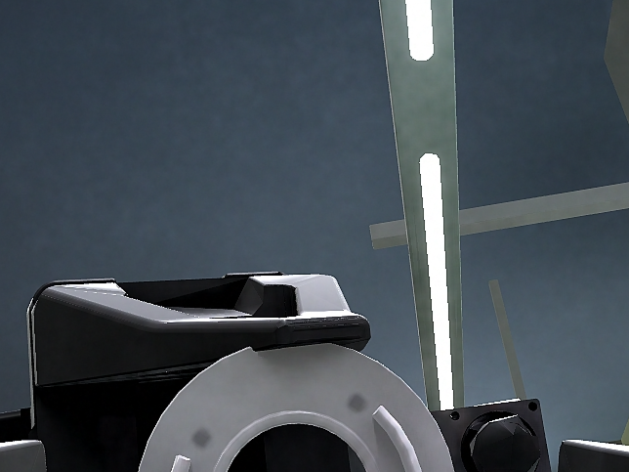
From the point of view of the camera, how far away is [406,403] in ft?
0.425

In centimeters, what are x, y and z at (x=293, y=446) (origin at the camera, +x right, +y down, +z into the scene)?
(-0.5, 4.7, 20.0)

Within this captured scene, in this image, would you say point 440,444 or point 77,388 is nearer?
point 440,444

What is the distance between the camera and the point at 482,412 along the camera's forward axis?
24.0cm

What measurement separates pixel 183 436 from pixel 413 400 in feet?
0.110

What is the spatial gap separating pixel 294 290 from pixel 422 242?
1197mm

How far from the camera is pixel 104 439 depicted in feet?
0.608

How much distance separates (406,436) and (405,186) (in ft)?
3.718

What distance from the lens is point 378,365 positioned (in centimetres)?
13.0

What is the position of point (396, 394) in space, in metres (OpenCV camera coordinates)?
(0.012, 0.023, 0.130)

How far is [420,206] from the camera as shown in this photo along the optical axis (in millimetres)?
1296

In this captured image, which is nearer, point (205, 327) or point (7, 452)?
point (7, 452)

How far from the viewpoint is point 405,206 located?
1292mm

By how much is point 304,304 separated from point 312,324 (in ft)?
0.137

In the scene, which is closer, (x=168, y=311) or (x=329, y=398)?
(x=329, y=398)

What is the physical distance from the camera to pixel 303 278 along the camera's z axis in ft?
0.656

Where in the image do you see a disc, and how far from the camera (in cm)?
(173, 449), 12.8 cm

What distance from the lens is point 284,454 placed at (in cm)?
19.9
